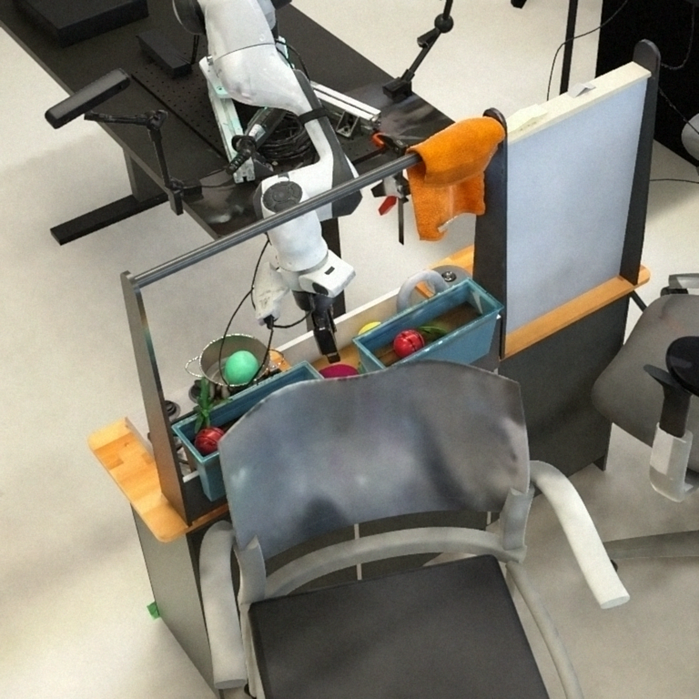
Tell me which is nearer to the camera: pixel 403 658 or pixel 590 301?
pixel 403 658

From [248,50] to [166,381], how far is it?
49.64 inches

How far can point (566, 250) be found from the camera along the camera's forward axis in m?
2.402

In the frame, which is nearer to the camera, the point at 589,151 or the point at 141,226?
the point at 589,151

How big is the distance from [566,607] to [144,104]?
1.427m

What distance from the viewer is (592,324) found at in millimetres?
2557

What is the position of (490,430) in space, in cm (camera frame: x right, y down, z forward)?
(22.8, 13.1, 208.1)

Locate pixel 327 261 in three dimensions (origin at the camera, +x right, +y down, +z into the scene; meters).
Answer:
(-0.038, -0.148, 2.163)

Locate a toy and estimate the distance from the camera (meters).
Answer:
[406,340], 2.207 meters

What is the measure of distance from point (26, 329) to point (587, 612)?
1.638 meters

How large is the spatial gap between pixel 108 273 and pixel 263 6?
1.454 meters

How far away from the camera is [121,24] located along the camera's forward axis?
3.099 meters

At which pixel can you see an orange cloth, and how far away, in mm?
(436, 180), 2039 mm

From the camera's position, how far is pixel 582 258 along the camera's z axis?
2448mm

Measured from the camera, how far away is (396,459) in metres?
2.135

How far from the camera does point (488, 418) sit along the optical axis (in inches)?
81.75

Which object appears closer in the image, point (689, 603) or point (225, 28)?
point (225, 28)

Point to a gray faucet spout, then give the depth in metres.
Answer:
(436, 281), 2.279 metres

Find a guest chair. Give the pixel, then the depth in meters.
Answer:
(431, 406), 2.105 meters

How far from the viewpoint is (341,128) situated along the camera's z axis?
2.712 m

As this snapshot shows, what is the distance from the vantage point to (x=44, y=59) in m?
3.015
